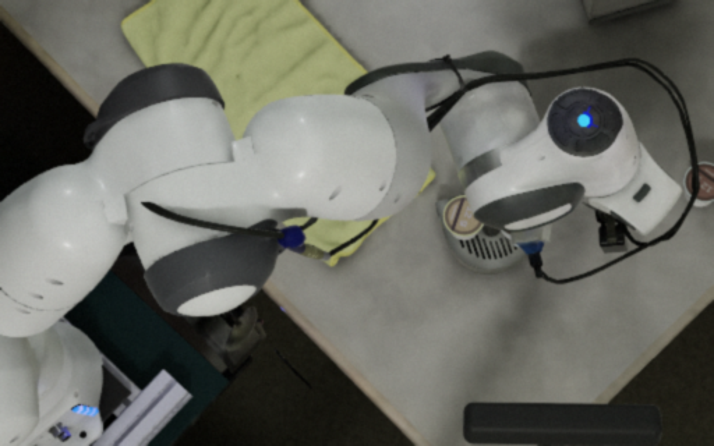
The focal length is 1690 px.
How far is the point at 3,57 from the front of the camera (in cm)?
289.6

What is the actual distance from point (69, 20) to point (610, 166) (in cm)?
78.4

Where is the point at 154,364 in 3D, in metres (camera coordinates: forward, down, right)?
(1.994, 0.167, -0.239)

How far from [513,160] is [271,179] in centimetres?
32.6

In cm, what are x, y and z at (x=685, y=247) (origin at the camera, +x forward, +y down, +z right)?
(197.8, 2.9, 38.4)

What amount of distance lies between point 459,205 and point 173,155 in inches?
23.74

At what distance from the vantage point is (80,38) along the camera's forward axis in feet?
6.848

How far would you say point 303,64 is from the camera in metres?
2.046

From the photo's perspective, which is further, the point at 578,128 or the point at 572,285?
the point at 572,285

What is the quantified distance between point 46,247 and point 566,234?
78.5 centimetres

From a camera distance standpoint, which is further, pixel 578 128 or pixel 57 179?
pixel 578 128

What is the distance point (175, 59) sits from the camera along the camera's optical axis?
2.064m

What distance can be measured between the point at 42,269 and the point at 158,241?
0.340 feet

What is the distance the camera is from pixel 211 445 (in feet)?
8.912

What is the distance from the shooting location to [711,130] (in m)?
2.010

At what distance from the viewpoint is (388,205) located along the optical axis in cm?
147.7

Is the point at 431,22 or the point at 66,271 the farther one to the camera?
the point at 431,22

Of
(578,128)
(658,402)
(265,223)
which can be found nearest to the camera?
(265,223)

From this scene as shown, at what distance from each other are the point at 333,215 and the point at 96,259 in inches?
8.08

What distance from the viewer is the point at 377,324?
1.980 metres

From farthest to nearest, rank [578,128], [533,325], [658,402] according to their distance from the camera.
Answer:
[658,402], [533,325], [578,128]

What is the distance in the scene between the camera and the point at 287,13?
2061 mm

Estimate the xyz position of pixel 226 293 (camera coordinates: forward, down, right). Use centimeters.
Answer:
(138.5, 5.8, -10.7)
